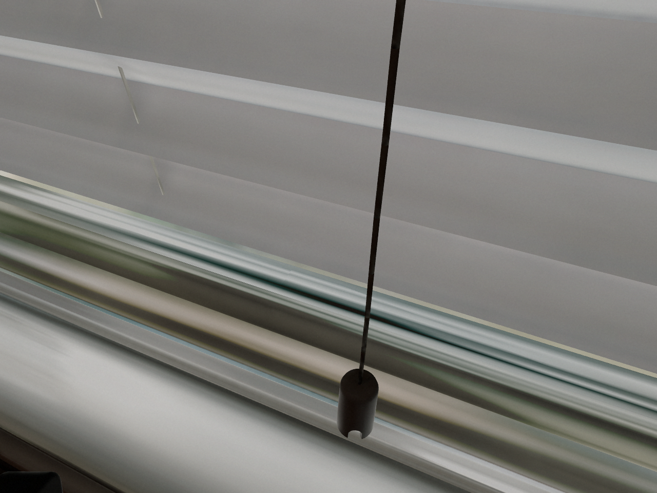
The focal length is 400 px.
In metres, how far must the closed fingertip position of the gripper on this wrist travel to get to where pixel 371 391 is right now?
0.051

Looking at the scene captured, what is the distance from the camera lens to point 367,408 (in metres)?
0.122

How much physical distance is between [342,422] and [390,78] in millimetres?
107

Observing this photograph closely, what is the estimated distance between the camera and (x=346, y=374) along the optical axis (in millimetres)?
126

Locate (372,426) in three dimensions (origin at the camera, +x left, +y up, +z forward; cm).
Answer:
(-1.5, -6.0, 13.3)

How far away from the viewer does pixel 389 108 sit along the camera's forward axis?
0.065 meters

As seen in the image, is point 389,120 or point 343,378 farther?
point 343,378

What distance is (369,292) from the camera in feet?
0.313

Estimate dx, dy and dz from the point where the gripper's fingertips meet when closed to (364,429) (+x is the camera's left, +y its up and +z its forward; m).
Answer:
(-0.006, -0.020, 0.058)

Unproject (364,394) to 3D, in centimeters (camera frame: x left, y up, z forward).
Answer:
(-1.1, -4.4, 12.0)

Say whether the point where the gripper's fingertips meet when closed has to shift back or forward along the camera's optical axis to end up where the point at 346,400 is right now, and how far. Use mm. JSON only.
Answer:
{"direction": "forward", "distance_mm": 50}

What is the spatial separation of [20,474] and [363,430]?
9.6 cm

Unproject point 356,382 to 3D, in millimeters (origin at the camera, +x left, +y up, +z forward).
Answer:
(-9, -42, 124)

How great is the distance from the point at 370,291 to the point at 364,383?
0.139 feet

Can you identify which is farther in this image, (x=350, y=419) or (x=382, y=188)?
(x=350, y=419)

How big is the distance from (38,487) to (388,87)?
0.074 m

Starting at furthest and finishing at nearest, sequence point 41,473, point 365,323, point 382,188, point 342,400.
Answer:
point 342,400
point 365,323
point 382,188
point 41,473

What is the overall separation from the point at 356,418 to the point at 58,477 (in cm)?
8.6

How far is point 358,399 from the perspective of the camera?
0.392 ft

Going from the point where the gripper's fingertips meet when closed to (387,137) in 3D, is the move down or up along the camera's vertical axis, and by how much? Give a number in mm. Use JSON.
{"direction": "up", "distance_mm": 58}

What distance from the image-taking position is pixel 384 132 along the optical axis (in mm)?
68

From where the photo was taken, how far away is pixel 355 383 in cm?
12.3

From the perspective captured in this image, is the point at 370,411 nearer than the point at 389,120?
No

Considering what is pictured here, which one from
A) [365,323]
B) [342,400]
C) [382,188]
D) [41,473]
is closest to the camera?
[41,473]

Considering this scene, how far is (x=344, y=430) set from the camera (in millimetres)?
131

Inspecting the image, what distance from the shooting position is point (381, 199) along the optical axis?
0.078 m
